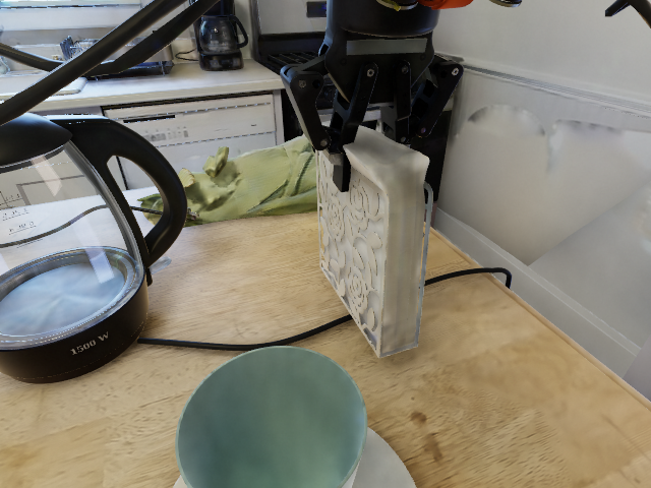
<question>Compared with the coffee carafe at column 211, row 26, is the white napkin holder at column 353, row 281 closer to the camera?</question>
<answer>yep</answer>
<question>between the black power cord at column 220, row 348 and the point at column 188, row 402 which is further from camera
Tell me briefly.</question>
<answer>Farther: the black power cord at column 220, row 348</answer>
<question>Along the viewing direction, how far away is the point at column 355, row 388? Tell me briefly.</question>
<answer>About 19.9 centimeters from the camera.</answer>
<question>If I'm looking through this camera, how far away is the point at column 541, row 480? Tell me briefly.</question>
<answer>About 28.7 centimeters.</answer>
